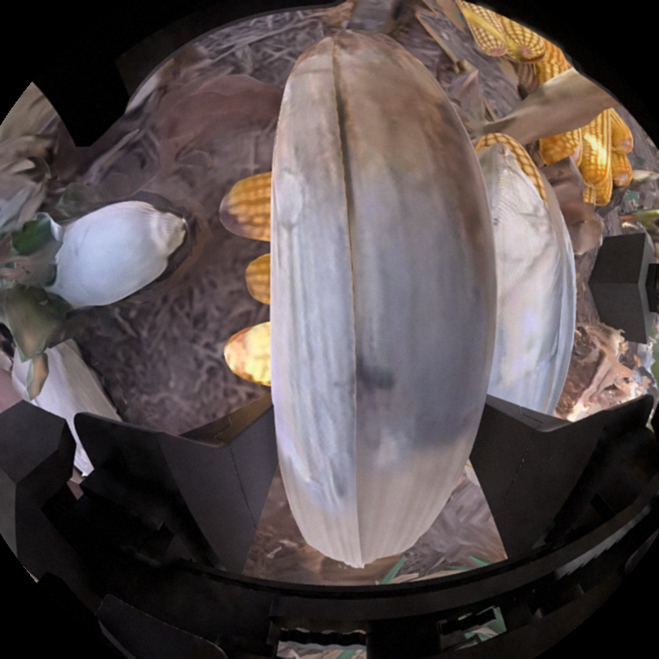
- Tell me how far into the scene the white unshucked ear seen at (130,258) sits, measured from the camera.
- 110 mm
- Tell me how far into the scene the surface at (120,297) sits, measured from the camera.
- 127 mm
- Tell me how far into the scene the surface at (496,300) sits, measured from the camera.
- 68 mm
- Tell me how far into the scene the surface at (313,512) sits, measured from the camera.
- 75 mm
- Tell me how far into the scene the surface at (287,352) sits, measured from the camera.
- 72 mm
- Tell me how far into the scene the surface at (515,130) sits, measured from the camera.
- 122 mm
